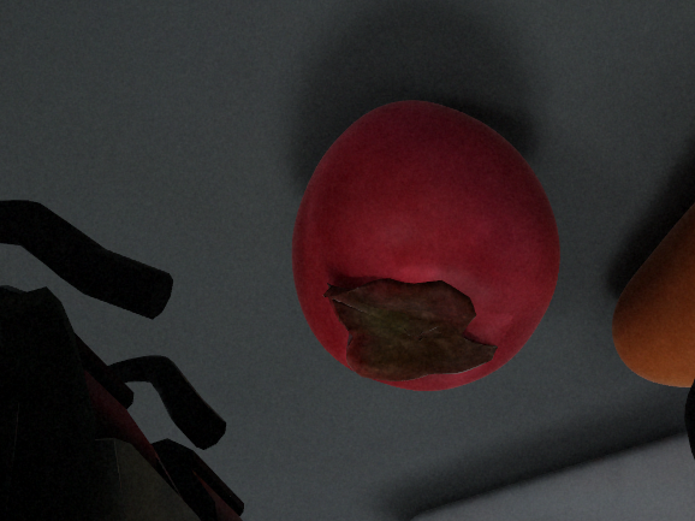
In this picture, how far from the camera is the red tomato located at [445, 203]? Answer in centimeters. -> 15.0 centimeters.
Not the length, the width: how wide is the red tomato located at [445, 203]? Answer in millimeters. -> 74 millimeters.
